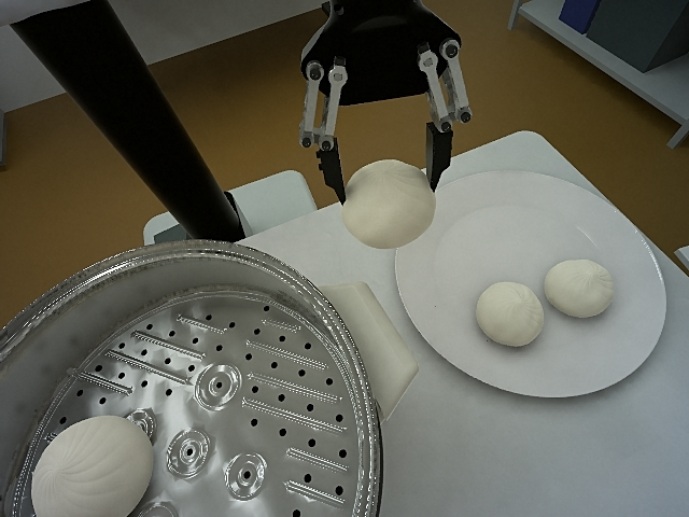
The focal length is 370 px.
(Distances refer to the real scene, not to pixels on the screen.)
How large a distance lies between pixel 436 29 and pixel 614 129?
176.7 centimetres

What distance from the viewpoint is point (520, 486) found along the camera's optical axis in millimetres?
379

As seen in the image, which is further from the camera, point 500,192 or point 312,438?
point 500,192

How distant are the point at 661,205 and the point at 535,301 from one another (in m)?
1.338

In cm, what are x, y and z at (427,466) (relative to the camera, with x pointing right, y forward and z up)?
(8.8, 39.6, -22.1)

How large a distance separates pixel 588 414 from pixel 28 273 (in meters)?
1.912

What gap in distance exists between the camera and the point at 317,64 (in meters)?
0.209

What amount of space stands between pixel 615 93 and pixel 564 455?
1851 millimetres

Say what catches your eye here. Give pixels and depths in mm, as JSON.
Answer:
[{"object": "white steamed baozi", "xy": [102, 475], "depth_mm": 248}]

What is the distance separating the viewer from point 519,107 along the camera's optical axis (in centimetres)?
167.9

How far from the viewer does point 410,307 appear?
46.5cm

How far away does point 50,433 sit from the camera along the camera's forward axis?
1.002ft

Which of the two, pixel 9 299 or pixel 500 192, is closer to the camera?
pixel 500 192

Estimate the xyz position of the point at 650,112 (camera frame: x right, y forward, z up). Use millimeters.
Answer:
(1292, 1578, 615)

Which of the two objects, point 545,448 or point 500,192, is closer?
point 545,448

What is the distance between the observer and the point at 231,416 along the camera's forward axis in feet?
0.973

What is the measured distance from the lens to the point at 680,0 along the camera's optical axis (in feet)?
4.336

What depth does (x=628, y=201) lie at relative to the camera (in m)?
1.377
